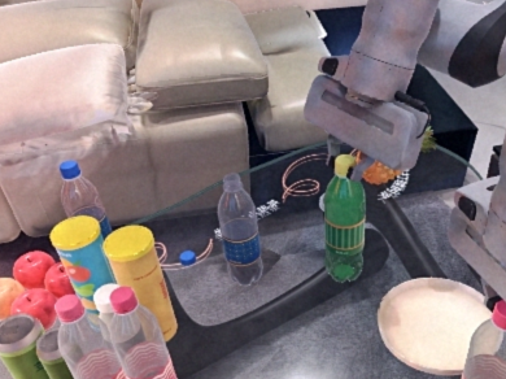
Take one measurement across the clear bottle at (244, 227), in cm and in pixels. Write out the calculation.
Real span ~ 6.3 cm
Edge pixels: (220, 231), (258, 226)
Span in the image = sqrt((258 - 220)**2 + (231 - 226)**2) = 38 px
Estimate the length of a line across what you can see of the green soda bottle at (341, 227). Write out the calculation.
Real span ~ 6.1 cm
Edge pixels: (324, 227), (364, 227)
Span in the image = 364 - 324 = 40 px
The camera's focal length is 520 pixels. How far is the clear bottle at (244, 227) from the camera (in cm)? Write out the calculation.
Distance = focal length * real span / span in the image = 520 * 6.3 / 38 = 86.2 cm
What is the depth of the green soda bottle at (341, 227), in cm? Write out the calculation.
Distance = focal length * real span / span in the image = 520 * 6.1 / 40 = 79.3 cm
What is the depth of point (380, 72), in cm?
66.2
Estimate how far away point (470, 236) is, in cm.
58.5
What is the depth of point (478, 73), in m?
0.675
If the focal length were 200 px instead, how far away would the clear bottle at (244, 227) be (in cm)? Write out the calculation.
Distance = focal length * real span / span in the image = 200 * 6.3 / 38 = 33.2 cm
